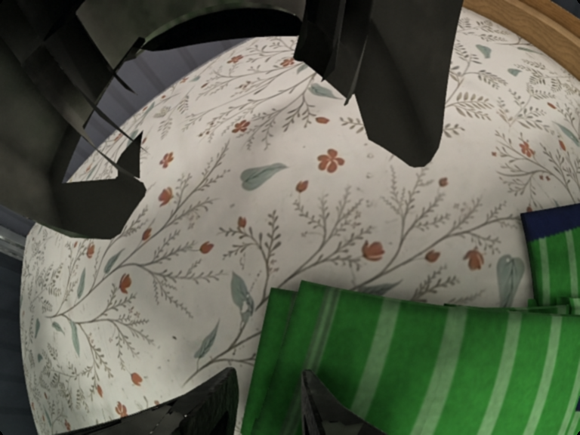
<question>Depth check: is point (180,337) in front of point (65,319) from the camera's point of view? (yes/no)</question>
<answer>yes</answer>
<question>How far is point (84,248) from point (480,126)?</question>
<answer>35.8 cm</answer>
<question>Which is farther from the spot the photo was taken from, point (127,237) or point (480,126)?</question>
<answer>point (127,237)</answer>
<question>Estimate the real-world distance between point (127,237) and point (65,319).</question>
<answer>13.1 cm</answer>
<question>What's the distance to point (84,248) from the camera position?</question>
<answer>19.0 cm</answer>
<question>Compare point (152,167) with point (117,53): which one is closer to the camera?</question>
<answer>point (117,53)</answer>
